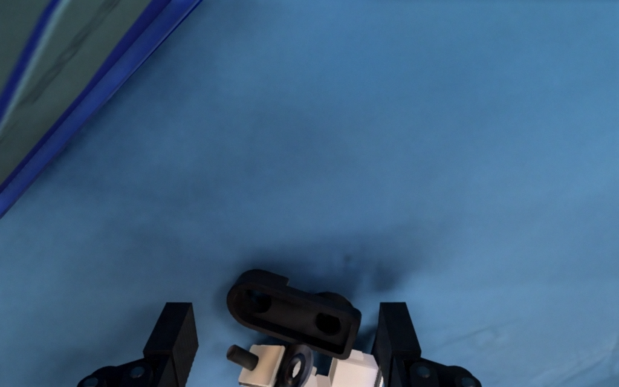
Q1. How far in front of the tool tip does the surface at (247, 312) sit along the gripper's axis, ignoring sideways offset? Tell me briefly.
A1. 17 millimeters more.

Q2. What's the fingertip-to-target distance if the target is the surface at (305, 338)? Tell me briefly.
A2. The fingertips are 18 millimeters from the surface at (305, 338).

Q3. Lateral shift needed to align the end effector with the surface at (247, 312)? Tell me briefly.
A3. My estimate is 15 millimeters left.

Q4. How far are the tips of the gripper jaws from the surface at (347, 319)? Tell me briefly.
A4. It measures 20 millimeters.

